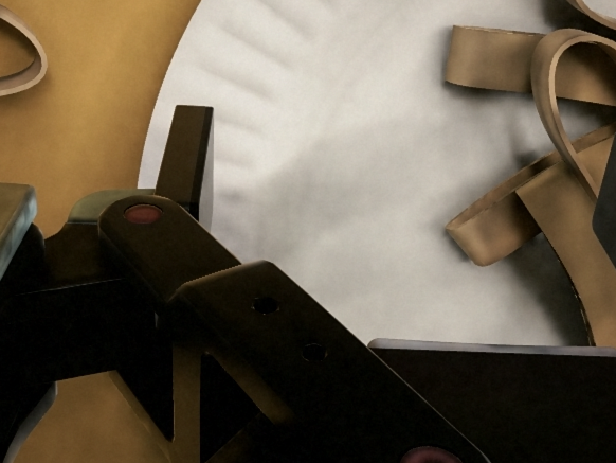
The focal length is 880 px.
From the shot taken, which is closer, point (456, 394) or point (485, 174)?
point (456, 394)

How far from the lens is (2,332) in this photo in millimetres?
113

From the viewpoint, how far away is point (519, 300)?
0.751 ft

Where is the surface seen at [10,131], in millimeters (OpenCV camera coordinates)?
(-71, -24, 210)

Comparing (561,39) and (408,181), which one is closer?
(561,39)

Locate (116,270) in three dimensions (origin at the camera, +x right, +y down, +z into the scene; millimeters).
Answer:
(-25, 5, 115)

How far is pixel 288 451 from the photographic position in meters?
0.09

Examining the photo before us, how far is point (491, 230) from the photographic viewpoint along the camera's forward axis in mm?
212

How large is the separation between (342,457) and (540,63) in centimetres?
13.6

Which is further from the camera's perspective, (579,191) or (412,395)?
(579,191)

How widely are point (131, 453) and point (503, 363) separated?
165mm

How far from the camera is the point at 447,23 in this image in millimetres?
205

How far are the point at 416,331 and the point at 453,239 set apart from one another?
26 mm

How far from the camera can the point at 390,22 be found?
20.2 centimetres

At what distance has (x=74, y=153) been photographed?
21.2 cm

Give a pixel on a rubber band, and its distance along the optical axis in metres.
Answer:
(491, 60), 0.198 metres

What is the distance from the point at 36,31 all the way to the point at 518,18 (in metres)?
0.11

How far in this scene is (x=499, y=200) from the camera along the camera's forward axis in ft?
0.69
